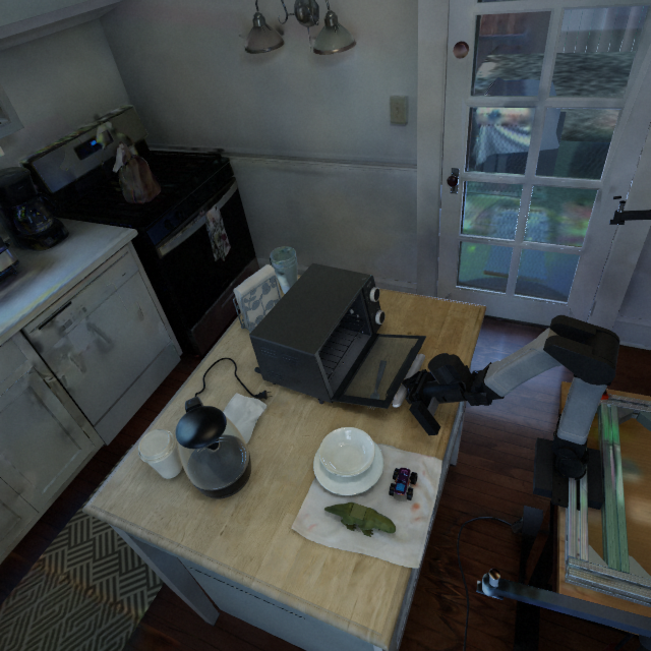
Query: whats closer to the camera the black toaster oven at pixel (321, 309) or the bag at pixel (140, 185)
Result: The black toaster oven.
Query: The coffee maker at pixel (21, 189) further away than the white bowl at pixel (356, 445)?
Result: Yes.
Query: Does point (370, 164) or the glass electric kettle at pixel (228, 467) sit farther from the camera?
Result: Point (370, 164).
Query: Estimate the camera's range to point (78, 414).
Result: About 220 cm.
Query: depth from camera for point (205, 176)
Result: About 258 cm.
